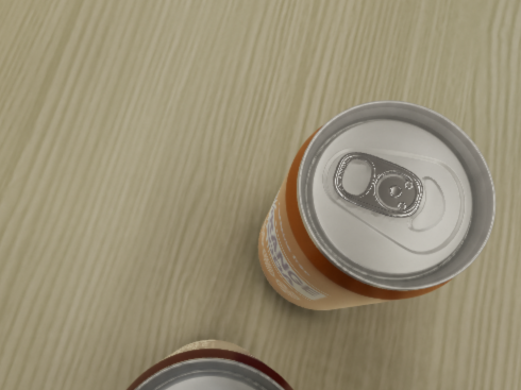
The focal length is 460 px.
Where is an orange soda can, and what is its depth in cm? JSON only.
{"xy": [363, 243], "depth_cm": 12.4}
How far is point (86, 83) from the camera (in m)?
0.247
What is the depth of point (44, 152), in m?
0.238
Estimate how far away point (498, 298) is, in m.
0.222
